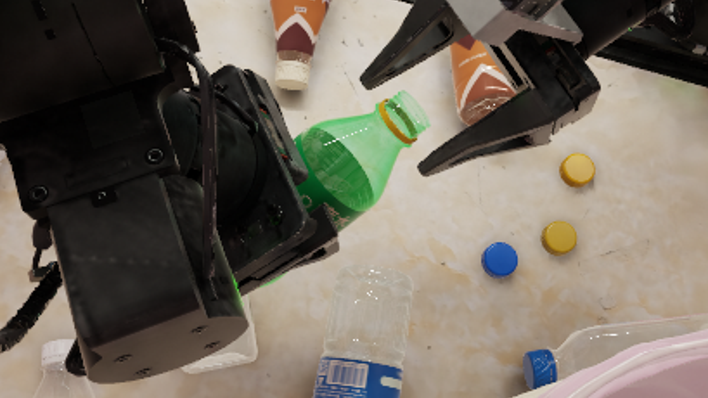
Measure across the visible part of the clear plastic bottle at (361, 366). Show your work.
Actual size: about 6.2 cm
Edge pixels: (320, 358), (403, 374)
Size in the image = sqrt((403 - 320)^2 + (374 - 358)^2) = 85 px
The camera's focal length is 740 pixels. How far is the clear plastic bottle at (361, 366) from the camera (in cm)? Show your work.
Distance = focal length * actual size / size in the image = 740 * 6.2 / 85 = 54.0 cm
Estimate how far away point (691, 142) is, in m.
0.674
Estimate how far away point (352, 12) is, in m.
0.672
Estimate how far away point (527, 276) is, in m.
0.621
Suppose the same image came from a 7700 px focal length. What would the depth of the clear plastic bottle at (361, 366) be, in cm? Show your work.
Distance = focal length * actual size / size in the image = 7700 * 6.2 / 85 = 561.6 cm
